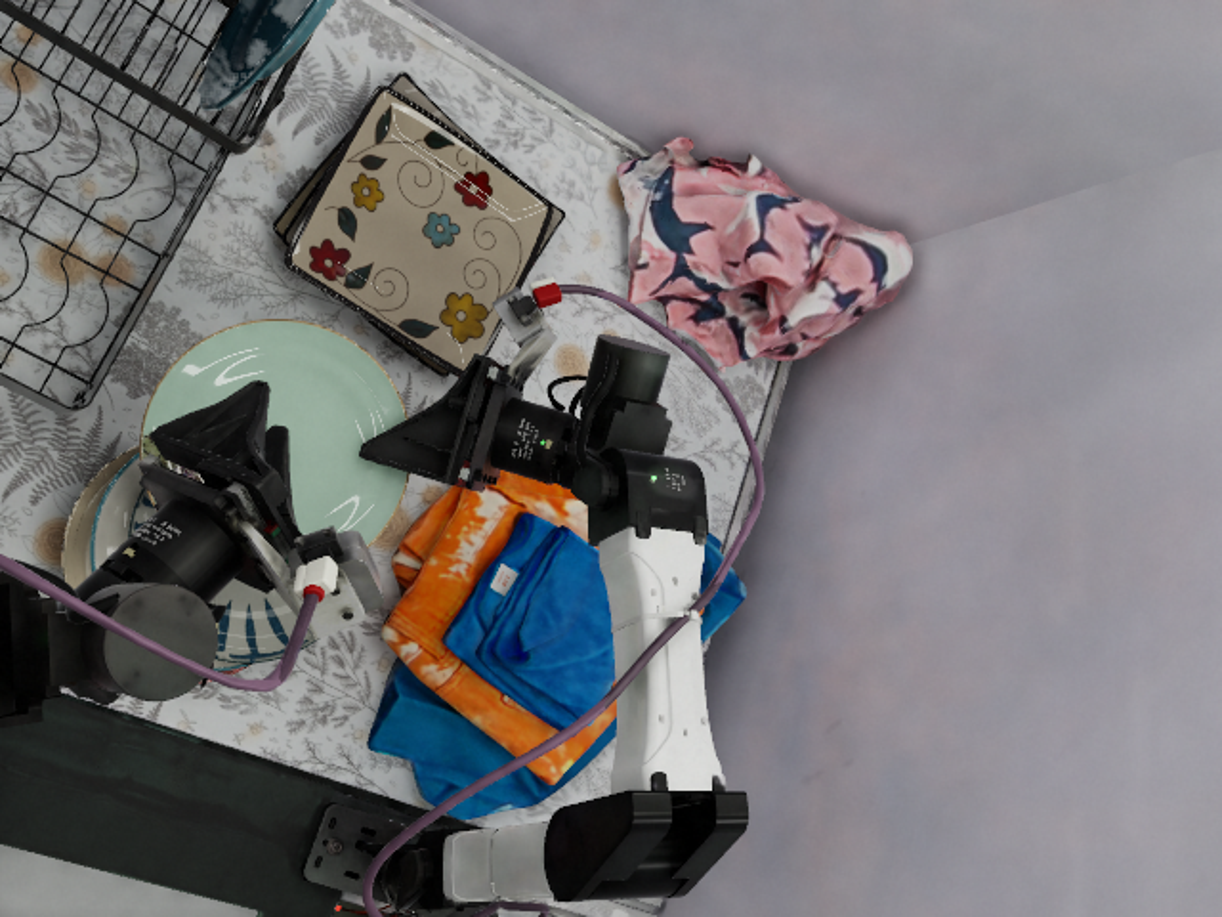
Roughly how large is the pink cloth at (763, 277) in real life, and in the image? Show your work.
Actual size ~ 30.0 cm
Edges: (624, 203), (855, 326)
Size in pixels = sqrt((855 - 624)**2 + (326 - 203)**2) = 262 px
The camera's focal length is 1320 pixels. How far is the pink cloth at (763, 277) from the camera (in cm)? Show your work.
Depth = focal length * actual size / size in pixels = 1320 * 30.0 / 262 = 151.1 cm
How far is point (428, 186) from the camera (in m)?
1.269
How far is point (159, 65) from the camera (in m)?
1.179
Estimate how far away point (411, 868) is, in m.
1.104
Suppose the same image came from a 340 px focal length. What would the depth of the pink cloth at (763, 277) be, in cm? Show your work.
Depth = focal length * actual size / size in pixels = 340 * 30.0 / 262 = 38.9 cm
